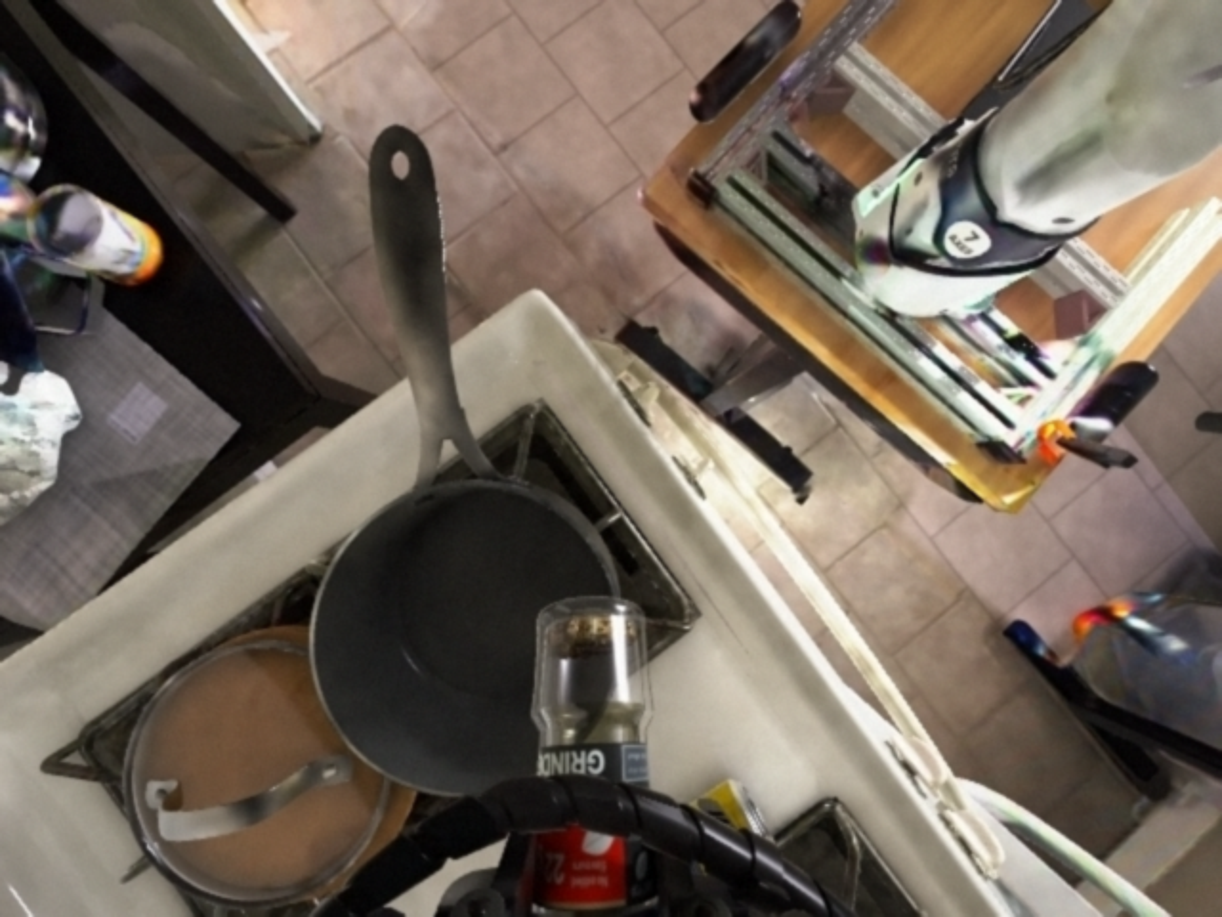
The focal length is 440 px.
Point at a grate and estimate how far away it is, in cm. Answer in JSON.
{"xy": [54, 759], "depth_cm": 30.9}
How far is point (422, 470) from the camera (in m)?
0.236
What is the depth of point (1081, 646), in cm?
126.6
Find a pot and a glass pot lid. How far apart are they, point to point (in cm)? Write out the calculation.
Pot: at (411, 631), depth ≈ 30.7 cm
Glass pot lid: at (212, 746), depth ≈ 27.5 cm
Offset in the image plane ≈ 12.5 cm
Depth offset = 30.7 - 27.5 = 3.2 cm
Straight-line distance = √(offset in the image plane² + depth offset²) = √(12.5² + 3.2²) = 12.9 cm
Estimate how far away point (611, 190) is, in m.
1.287
